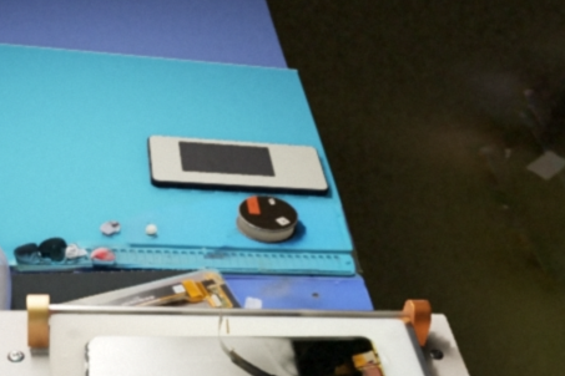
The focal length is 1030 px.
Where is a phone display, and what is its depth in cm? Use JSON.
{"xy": [145, 370], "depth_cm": 53.3}
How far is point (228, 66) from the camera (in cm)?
104.1
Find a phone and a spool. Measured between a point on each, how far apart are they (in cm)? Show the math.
Phone: at (193, 172), depth ≈ 86.8 cm
Spool: at (258, 227), depth ≈ 81.9 cm
Gap across the image ≈ 8.0 cm
Depth gap = 86.8 - 81.9 = 4.9 cm
Straight-line distance = √(gap across the image² + depth gap²) = √(8.0² + 4.9²) = 9.4 cm
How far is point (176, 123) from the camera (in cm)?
93.6
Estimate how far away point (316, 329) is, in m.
0.595
